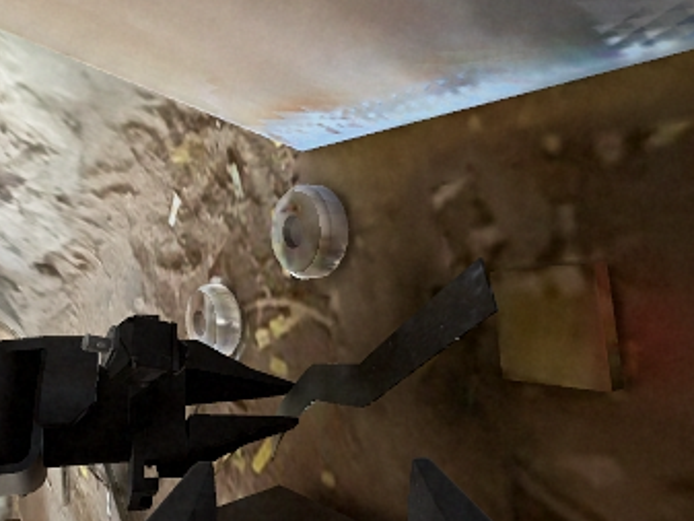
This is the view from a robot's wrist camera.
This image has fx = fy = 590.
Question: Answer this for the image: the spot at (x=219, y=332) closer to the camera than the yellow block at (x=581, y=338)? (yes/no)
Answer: No.

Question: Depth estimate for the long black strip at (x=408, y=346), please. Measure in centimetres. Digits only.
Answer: 24.7

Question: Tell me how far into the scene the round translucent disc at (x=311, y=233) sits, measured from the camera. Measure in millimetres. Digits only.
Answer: 462

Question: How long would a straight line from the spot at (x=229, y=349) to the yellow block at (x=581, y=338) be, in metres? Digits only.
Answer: 0.375

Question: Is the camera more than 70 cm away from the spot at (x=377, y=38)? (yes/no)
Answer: No.

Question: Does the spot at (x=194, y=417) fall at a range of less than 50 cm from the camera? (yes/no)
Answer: Yes.

